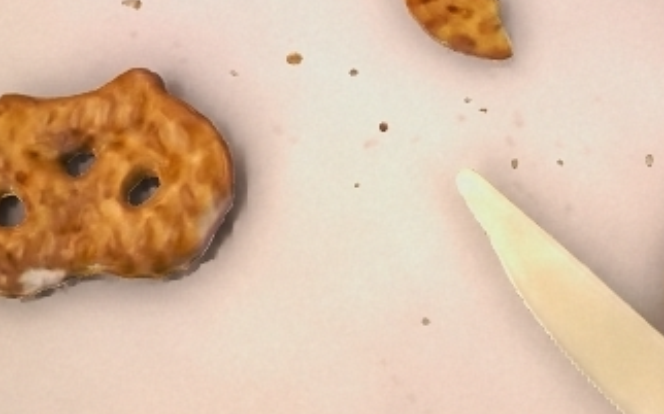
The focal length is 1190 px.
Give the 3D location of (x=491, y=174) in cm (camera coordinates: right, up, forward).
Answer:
(3.2, 0.7, 23.7)

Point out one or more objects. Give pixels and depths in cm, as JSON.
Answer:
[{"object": "half cracker", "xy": [481, 31], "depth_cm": 24.1}, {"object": "cookie", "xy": [170, 225], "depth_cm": 23.2}, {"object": "cream plastic knife", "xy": [619, 340], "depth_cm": 22.3}]

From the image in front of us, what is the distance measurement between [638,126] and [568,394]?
5.6 centimetres

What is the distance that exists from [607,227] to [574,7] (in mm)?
47

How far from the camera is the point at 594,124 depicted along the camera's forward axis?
0.783 ft

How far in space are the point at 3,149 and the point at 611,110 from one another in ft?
0.401

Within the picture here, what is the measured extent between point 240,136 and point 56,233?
0.041 m

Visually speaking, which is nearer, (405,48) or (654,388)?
(654,388)

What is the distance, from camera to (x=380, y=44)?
0.808 feet

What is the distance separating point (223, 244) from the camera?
23.7cm

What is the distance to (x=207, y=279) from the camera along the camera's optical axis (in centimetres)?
23.5

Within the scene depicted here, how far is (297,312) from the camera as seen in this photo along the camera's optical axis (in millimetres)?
232

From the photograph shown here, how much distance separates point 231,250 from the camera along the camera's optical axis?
23.7 cm

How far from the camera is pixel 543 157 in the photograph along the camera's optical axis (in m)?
0.237

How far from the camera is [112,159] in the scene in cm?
23.6

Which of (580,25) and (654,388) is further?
(580,25)

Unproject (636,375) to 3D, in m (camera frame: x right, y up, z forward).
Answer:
(0.057, -0.032, 0.222)
